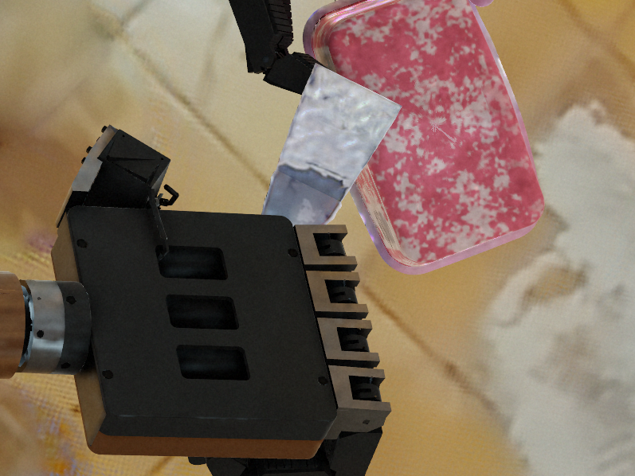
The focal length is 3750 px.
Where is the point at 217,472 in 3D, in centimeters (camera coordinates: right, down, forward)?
(-4.9, 11.5, 184.3)

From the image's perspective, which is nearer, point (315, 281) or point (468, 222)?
point (315, 281)

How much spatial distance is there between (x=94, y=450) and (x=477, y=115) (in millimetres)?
373

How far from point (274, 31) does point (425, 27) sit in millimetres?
83

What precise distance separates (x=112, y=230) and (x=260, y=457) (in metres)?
0.13

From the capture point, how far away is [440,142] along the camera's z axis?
81.08 inches

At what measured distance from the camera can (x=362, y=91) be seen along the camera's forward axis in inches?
78.16

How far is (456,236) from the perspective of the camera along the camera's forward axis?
6.764 ft

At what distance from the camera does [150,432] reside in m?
1.78

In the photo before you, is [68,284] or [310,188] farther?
[310,188]

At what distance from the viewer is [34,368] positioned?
1793 millimetres

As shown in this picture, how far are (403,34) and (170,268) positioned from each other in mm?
272

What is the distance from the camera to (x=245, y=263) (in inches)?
72.83

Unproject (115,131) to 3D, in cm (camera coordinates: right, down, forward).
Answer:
(-10.0, -5.3, 186.2)

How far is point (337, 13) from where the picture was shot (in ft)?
6.90

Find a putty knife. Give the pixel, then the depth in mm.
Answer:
(346, 126), 1983 mm

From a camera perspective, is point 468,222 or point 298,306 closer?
point 298,306

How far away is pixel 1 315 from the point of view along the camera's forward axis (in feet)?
5.81
